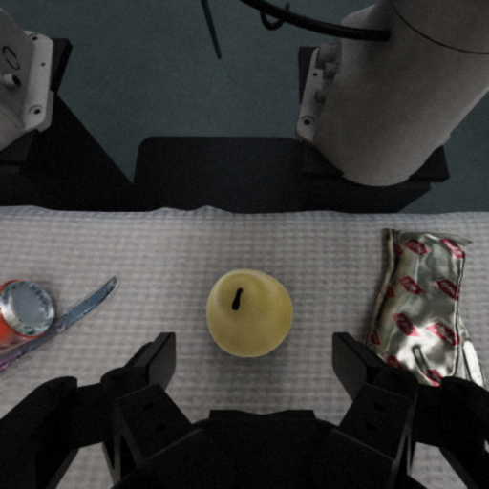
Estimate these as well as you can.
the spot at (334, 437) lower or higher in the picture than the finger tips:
lower
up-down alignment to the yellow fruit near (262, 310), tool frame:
1.0 centimetres up
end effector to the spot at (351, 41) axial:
10.3 centimetres
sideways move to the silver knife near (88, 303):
16.5 centimetres left
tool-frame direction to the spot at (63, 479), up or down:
down
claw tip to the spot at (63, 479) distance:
22.8 centimetres
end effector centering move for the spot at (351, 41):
9.6 centimetres right, 24.4 centimetres up
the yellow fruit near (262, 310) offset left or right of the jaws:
0.7 centimetres right
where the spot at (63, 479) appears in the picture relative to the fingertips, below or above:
below
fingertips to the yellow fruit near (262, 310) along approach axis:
2.9 centimetres
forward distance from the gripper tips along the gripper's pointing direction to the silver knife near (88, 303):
11.1 centimetres
